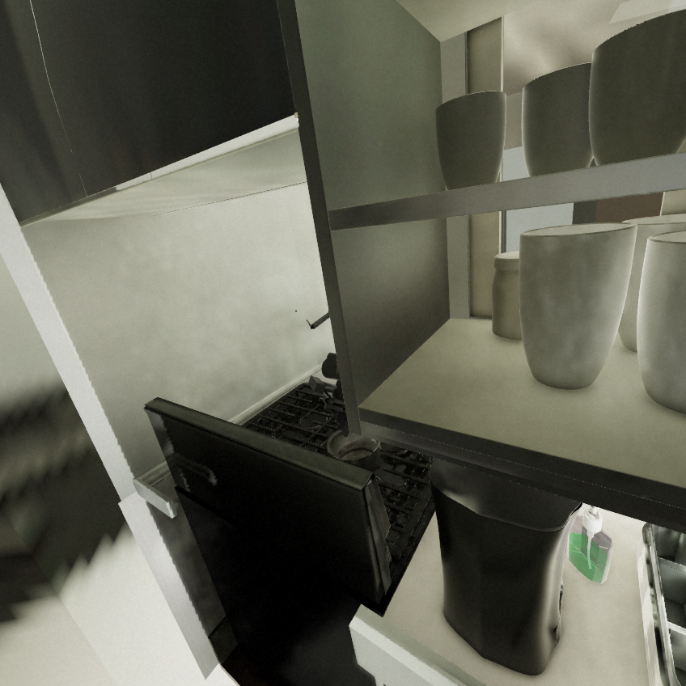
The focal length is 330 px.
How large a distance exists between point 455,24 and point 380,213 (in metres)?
0.347

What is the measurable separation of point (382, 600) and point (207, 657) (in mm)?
1155

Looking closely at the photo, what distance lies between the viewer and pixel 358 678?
0.823m

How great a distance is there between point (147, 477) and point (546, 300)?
4.009ft

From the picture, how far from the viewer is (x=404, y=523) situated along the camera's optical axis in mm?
789

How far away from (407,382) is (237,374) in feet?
3.482

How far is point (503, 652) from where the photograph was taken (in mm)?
507

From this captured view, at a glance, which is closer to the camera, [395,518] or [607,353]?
[607,353]

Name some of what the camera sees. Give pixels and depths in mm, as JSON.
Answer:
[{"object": "grey mug", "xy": [665, 76], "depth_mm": 233}, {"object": "soap bottle", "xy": [584, 556], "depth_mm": 591}, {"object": "stove", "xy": [403, 539], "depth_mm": 720}]

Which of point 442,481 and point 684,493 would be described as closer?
point 684,493

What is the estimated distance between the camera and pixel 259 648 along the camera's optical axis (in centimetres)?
122.2

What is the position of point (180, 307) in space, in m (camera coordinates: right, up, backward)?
(-0.524, 0.123, -1.131)

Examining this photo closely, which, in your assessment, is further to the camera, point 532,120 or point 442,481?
point 442,481

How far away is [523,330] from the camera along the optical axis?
32.6 cm

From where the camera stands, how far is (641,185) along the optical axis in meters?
0.160

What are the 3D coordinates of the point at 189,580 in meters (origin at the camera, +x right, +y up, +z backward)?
(-0.539, -0.859, -1.264)

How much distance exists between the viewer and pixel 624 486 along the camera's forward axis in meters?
0.220

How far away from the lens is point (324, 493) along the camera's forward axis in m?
0.609
